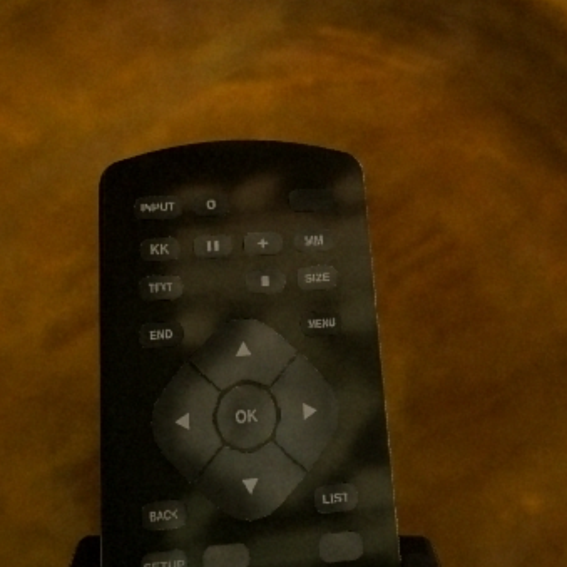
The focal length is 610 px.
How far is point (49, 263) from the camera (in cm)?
23.9
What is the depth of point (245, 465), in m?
0.110
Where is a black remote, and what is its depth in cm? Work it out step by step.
Location: (281, 552)
Edges: (100, 402), (384, 401)
Size in the image = √((384 - 100)² + (402 - 401)²) = 284 px
Real size ≈ 5.3 cm
Distance from the camera = focal length · real size / size in the image = 610 · 5.3 / 284 = 11.4 cm
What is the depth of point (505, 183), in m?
0.209
